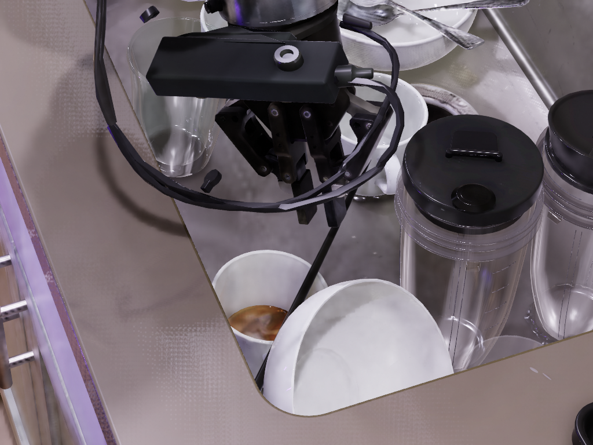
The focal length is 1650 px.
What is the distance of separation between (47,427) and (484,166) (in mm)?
555

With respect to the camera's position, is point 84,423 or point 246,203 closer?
point 246,203

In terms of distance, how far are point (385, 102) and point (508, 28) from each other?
1.453ft

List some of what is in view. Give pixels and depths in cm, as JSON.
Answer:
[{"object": "silver spoon", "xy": [460, 37], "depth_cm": 138.8}]

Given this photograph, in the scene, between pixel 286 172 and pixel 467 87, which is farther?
pixel 467 87

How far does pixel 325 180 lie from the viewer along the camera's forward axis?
1.198 metres

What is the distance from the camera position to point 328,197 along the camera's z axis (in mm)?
1049

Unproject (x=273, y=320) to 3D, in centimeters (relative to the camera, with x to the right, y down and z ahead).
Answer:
(-1.8, 7.5, 126.8)

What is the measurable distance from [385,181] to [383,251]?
0.189 feet

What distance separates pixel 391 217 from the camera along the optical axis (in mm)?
1368

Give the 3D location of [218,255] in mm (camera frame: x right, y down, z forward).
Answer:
(-63, 27, 1324)

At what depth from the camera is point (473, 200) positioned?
1.092 metres

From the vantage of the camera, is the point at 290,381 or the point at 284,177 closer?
the point at 290,381

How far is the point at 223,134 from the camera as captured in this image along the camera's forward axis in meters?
1.414

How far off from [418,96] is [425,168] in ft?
0.835

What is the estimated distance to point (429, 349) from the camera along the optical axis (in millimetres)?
1208

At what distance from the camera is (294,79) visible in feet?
3.441

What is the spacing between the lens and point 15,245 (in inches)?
53.05
